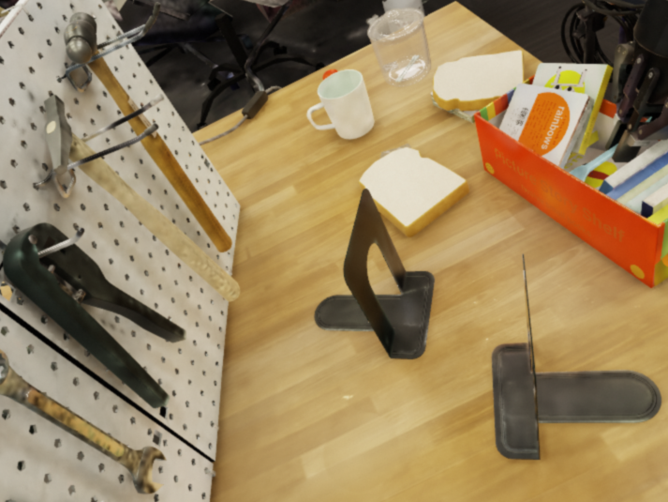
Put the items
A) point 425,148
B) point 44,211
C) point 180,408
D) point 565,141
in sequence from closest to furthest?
point 44,211
point 180,408
point 565,141
point 425,148

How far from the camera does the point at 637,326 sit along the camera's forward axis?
1.809 feet

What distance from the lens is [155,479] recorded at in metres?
0.507

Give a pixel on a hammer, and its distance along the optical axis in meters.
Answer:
(126, 192), 0.507 meters

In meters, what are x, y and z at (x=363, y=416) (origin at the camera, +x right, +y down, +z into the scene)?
(0.030, 0.171, 0.588)

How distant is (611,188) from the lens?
54.8 centimetres

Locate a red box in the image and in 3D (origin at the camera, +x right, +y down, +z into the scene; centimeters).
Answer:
(590, 215), at (26.8, -3.8, 58.7)

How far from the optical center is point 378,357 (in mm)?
627

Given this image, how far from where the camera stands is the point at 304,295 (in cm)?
72.1

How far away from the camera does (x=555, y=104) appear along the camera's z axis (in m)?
0.645

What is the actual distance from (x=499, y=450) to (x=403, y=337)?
160 millimetres

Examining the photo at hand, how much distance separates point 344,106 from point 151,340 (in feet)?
1.513

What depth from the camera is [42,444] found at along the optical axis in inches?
15.73

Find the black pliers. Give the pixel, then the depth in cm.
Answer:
(49, 290), 41.1 cm

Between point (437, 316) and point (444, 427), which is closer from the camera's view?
point (444, 427)

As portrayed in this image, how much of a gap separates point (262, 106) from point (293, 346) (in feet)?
1.805

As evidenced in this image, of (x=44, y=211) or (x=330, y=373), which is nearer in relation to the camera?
(x=44, y=211)

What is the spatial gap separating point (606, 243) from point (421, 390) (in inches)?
9.82

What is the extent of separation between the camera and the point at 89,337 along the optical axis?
1.438ft

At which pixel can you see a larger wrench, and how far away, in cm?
(7,377), 34.2 cm

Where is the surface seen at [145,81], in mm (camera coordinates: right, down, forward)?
(-232, -209, 689)
